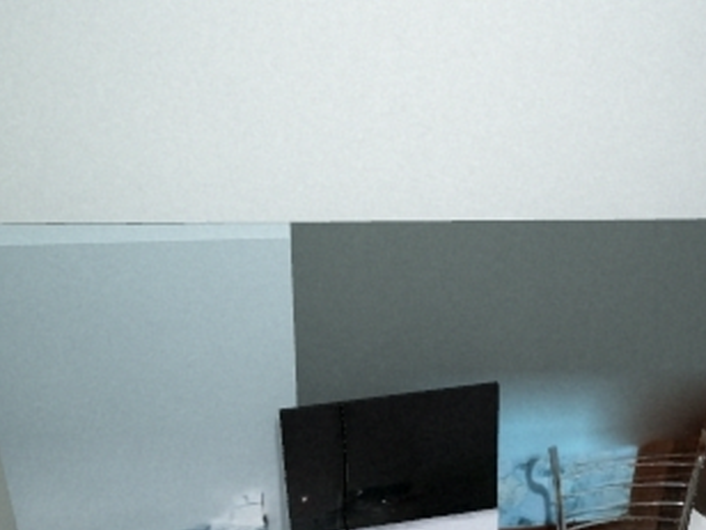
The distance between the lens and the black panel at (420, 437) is 186 cm.
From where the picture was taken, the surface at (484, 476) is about 191 cm away.
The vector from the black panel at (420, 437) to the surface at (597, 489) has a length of 44 cm.
